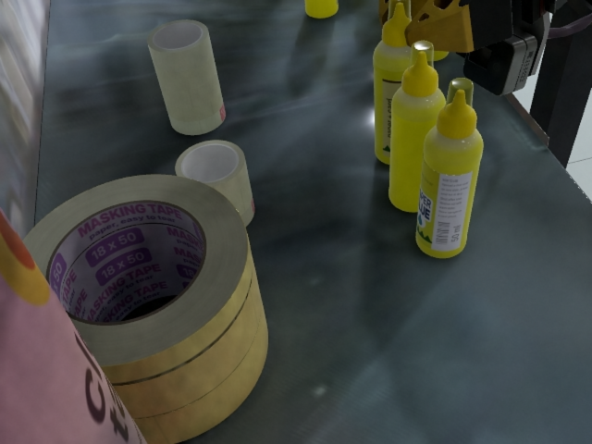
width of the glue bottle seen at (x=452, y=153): 3.1 centimetres.
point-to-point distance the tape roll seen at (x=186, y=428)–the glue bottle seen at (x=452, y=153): 20.1 centimetres.
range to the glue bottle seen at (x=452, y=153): 33.4 centimetres.
